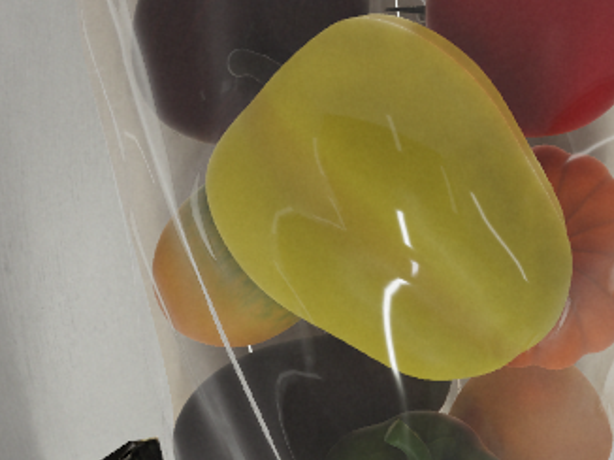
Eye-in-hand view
pixel 32,313 rearward offset from the clear zip top bag at 394,114 ... 18.2 centimeters
distance from camera to pixel 32,281 ... 27.0 centimeters
depth to pixel 72,394 ... 29.4 centimeters
depth of pixel 16,404 ... 30.6 centimeters
range to pixel 61,400 ... 29.7 centimeters
pixel 42,112 distance to camera ... 23.6 centimeters
pixel 72,138 depth from viewpoint ... 23.9 centimeters
